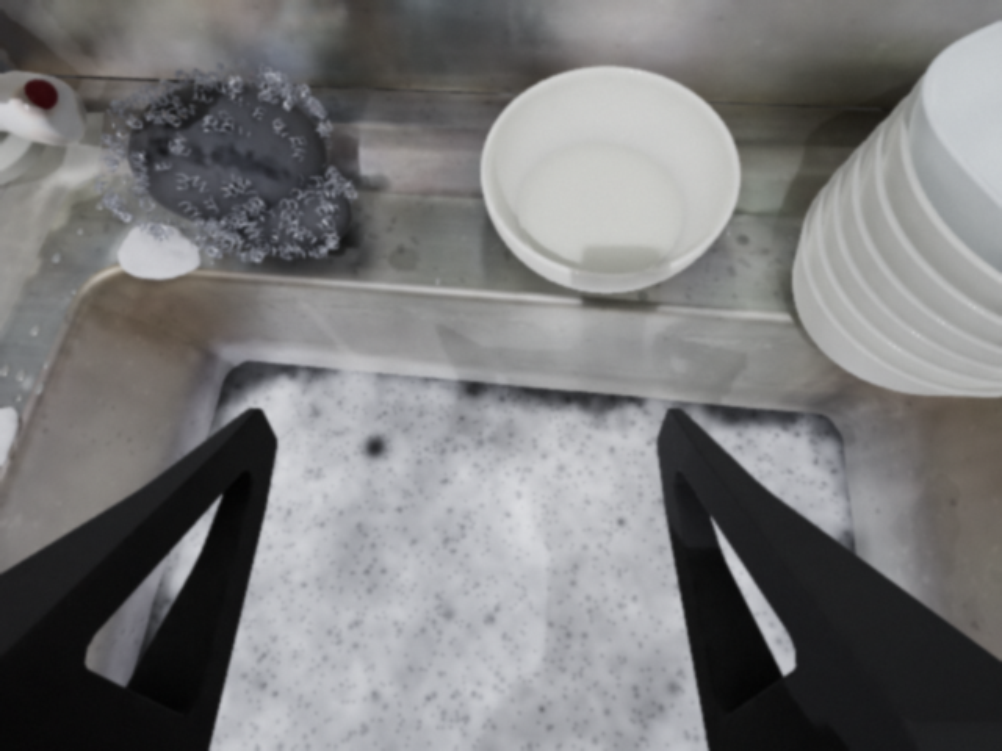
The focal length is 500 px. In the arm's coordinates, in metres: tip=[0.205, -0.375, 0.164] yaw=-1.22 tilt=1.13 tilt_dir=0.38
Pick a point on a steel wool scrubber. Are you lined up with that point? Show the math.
Steel wool scrubber: at (277, 196)
Going straight down, the gripper lands at: (503, 498)
Error right in the image: about -0.082 m
Error up in the image: about 0.102 m
Image right, in the arm's axes = (cos(yaw), sin(yaw)) = (cos(-1.22), sin(-1.22)) = (0.344, -0.939)
Image up, in the arm's axes = (-sin(yaw), cos(yaw)) = (0.939, 0.344)
Move = error right * image right + error up * image up = -0.082 * (0.344, -0.939) + 0.102 * (0.939, 0.344) = (0.068, 0.112) m
New position = tip + move = (0.205, -0.375) + (0.068, 0.112) = (0.273, -0.263) m
Distance to move = sqrt(0.068^2 + 0.112^2) = 0.131 m
Lined up (within 0.02 m)? 0.131 >= 0.02, so no
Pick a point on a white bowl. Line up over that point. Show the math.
White bowl: at (612, 155)
Going straight down, the gripper lands at: (503, 498)
Error right in the image: about 0.053 m
Error up in the image: about 0.128 m
Image right, in the arm's axes = (cos(yaw), sin(yaw)) = (cos(-1.22), sin(-1.22)) = (0.344, -0.939)
Image up, in the arm's axes = (-sin(yaw), cos(yaw)) = (0.939, 0.344)
Move = error right * image right + error up * image up = 0.053 * (0.344, -0.939) + 0.128 * (0.939, 0.344) = (0.138, -0.006) m
New position = tip + move = (0.205, -0.375) + (0.138, -0.006) = (0.343, -0.381) m
Distance to move = sqrt(0.138^2 + (-0.006)^2) = 0.138 m
Already lined up (within 0.02 m)? 0.138 >= 0.02, so no
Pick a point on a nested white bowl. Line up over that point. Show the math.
Nested white bowl: at (871, 337)
Going straight down, the gripper lands at: (503, 498)
Error right in the image: about 0.120 m
Error up in the image: about 0.032 m
Image right, in the arm's axes = (cos(yaw), sin(yaw)) = (cos(-1.22), sin(-1.22)) = (0.344, -0.939)
Image up, in the arm's axes = (-sin(yaw), cos(yaw)) = (0.939, 0.344)
Move = error right * image right + error up * image up = 0.120 * (0.344, -0.939) + 0.032 * (0.939, 0.344) = (0.071, -0.102) m
New position = tip + move = (0.205, -0.375) + (0.071, -0.102) = (0.276, -0.477) m
Distance to move = sqrt(0.071^2 + (-0.102)^2) = 0.124 m
Already lined up (within 0.02 m)? 0.124 >= 0.02, so no
